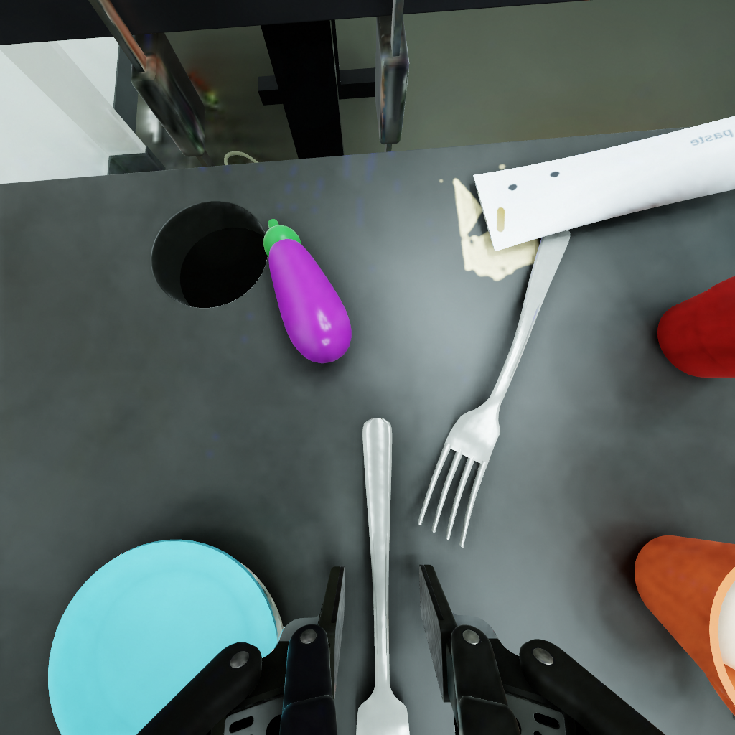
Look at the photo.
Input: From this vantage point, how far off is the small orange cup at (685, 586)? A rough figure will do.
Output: Maybe 4 inches.
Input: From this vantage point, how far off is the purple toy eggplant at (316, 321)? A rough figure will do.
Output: Maybe 5 inches.
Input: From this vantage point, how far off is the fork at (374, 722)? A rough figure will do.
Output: Maybe 5 inches.
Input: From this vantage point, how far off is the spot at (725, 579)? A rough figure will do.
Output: Maybe 4 inches.
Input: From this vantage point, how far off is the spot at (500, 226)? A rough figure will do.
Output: Maybe 6 inches.
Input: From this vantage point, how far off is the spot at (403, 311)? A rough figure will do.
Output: Maybe 6 inches.
